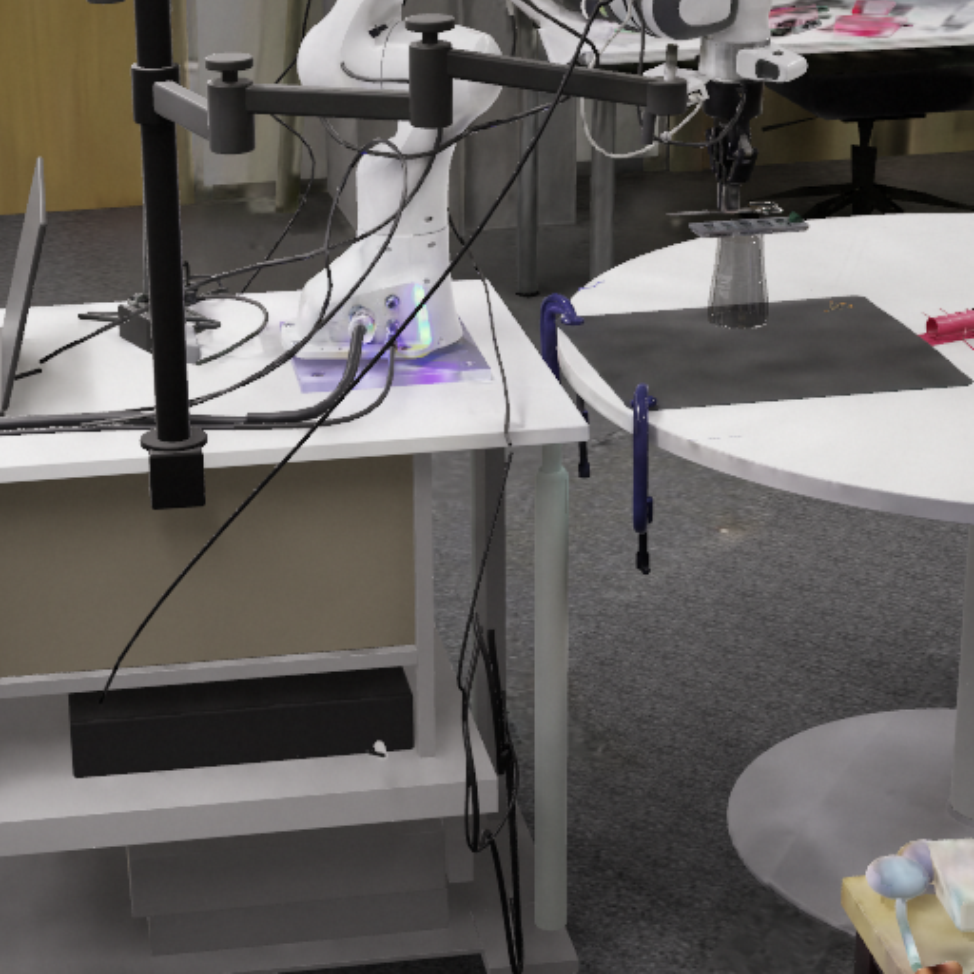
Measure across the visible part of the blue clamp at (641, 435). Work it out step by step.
Physical size ≈ 17.6 cm
Opposite edges: (637, 532), (644, 382)
Size in pixels = √((644 − 637)² + (532 − 382)²) = 150 px
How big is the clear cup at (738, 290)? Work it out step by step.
Physical size ≈ 12.1 cm
Opposite edges: (738, 235), (738, 329)
Size in pixels = 329 − 235 = 94 px
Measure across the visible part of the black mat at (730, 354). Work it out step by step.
Physical size ≈ 43.0 cm
Opposite edges: (591, 365), (924, 340)
Size in pixels = √((924 − 591)² + (365 − 340)²) = 334 px
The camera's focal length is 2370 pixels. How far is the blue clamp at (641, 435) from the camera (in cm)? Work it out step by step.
Depth = focal length × physical size / size in pixels = 2370 × 17.6 / 150 = 278.1 cm
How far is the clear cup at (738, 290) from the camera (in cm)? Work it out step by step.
Depth = focal length × physical size / size in pixels = 2370 × 12.1 / 94 = 305.1 cm
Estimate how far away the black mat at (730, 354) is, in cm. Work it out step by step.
Depth = focal length × physical size / size in pixels = 2370 × 43.0 / 334 = 305.1 cm
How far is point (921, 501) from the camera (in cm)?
251.5
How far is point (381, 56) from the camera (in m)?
2.763
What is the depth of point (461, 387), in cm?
279.6
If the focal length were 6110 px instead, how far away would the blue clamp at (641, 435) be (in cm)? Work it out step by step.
Depth = focal length × physical size / size in pixels = 6110 × 17.6 / 150 = 716.9 cm
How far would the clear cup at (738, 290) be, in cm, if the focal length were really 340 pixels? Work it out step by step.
Depth = focal length × physical size / size in pixels = 340 × 12.1 / 94 = 43.8 cm
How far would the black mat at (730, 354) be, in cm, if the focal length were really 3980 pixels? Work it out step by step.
Depth = focal length × physical size / size in pixels = 3980 × 43.0 / 334 = 512.4 cm
